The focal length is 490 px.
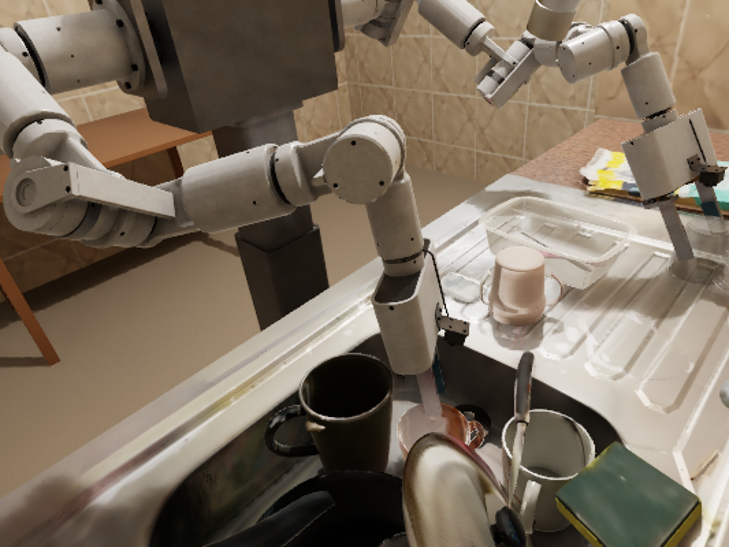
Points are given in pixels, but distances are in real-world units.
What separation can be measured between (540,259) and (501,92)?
0.419 m

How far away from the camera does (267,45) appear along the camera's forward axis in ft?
2.660

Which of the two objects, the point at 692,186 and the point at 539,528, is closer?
the point at 539,528

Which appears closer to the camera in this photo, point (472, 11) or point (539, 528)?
point (539, 528)

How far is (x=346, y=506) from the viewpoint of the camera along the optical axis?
0.558 meters

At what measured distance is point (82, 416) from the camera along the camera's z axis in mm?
1853

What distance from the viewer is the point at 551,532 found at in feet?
1.821

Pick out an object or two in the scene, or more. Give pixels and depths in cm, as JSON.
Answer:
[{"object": "clear mug", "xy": [717, 257], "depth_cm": 71.4}, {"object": "black handled utensil", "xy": [527, 376], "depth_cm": 60.3}]

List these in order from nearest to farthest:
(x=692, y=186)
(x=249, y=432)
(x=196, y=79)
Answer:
1. (x=249, y=432)
2. (x=196, y=79)
3. (x=692, y=186)

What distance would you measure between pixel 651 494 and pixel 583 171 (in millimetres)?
781

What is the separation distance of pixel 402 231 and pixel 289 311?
0.611 meters

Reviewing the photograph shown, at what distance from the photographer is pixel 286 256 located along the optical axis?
101.0cm

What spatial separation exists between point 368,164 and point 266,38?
524 mm

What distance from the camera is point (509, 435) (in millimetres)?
567

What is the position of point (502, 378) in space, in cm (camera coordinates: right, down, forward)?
(18.5, 14.0, 66.0)

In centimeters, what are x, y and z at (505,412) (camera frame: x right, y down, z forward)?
(19.5, 19.2, 68.2)

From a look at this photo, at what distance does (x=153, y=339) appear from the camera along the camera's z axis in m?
2.205

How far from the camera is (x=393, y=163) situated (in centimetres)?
40.7
